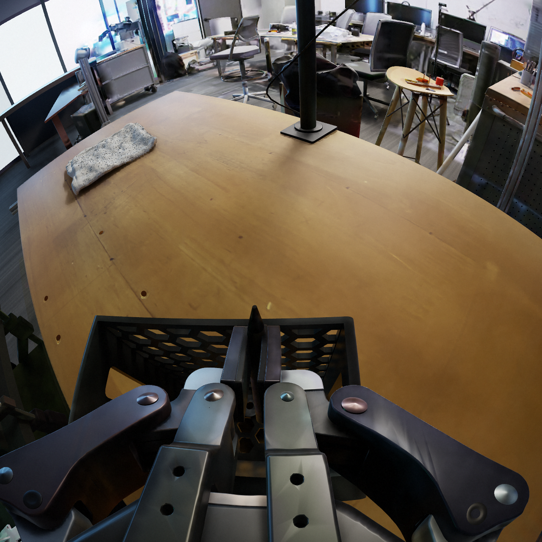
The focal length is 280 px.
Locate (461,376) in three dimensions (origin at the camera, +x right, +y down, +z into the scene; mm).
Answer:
(182, 101, 214)

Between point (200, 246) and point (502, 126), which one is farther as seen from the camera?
point (502, 126)

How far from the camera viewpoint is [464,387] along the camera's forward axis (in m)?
0.207

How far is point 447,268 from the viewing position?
288 millimetres

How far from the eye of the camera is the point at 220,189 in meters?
0.402

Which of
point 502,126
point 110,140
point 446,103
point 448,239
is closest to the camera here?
point 448,239

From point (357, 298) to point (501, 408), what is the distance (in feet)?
0.643

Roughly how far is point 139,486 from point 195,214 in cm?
34.8

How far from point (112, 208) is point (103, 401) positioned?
37.6cm

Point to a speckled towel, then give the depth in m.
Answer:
(93, 158), 0.510 m

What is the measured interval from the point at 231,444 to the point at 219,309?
0.221 meters

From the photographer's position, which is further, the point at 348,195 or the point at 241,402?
the point at 348,195

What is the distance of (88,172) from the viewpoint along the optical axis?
18.18 inches

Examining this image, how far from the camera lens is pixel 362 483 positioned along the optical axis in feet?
0.199

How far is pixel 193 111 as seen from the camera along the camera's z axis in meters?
0.619

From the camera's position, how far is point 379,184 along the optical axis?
1.258ft

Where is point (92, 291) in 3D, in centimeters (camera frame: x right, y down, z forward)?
(-22.8, 2.6, 31.0)

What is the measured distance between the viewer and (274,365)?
0.291 ft
